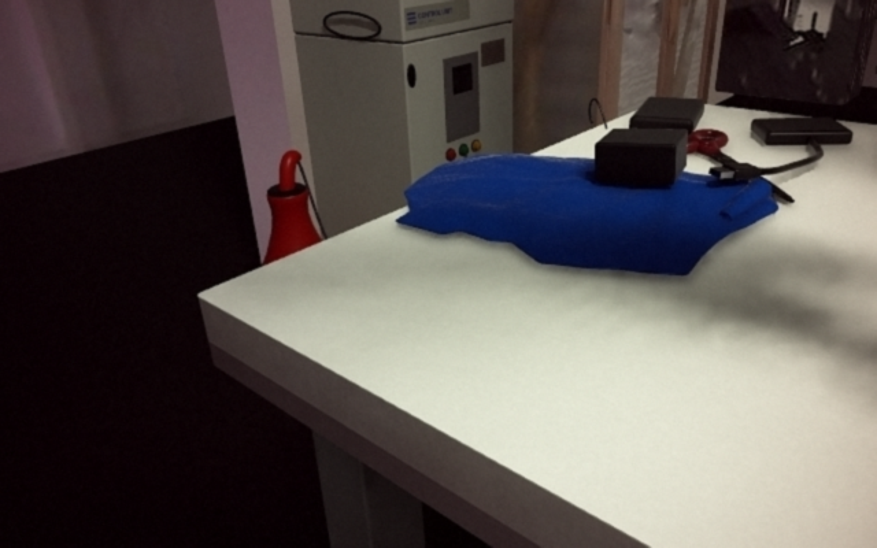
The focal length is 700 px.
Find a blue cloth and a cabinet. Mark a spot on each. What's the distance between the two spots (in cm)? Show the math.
Blue cloth: at (487, 188), depth: about 53.2 cm
Cabinet: at (465, 100), depth: about 168.8 cm
Difference across the image: about 35.4 cm
Depth difference = 168.8 - 53.2 = 115.6 cm
Straight-line distance = sqrt(difference across the image^2 + depth difference^2) = sqrt(35.4^2 + 115.6^2) = 120.9 cm
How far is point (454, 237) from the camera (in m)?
0.478
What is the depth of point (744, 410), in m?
0.299
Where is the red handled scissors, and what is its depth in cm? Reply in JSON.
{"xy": [702, 148], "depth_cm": 60.7}
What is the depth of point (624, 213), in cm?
48.2
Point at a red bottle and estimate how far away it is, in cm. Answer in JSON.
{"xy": [291, 197], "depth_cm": 159.5}
